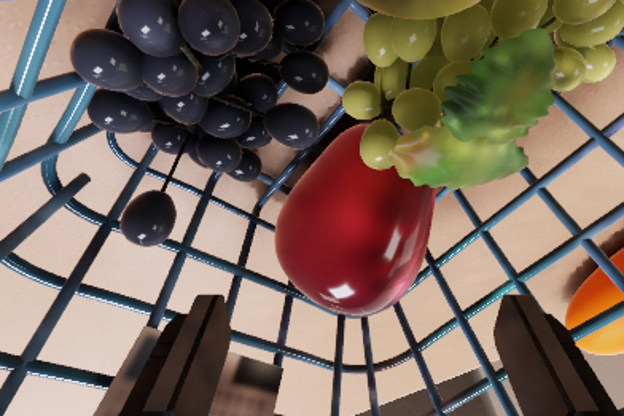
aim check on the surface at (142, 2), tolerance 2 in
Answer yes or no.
no
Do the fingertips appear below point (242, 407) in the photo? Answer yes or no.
no
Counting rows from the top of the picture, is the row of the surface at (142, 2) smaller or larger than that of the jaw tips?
smaller
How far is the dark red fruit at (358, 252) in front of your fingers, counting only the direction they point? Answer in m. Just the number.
0.026
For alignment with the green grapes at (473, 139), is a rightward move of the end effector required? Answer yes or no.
yes
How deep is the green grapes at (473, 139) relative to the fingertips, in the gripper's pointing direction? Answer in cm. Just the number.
2.8
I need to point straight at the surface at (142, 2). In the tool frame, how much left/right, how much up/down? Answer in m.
0.056 left, then 0.087 up
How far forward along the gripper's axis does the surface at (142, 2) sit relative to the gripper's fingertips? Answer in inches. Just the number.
0.5
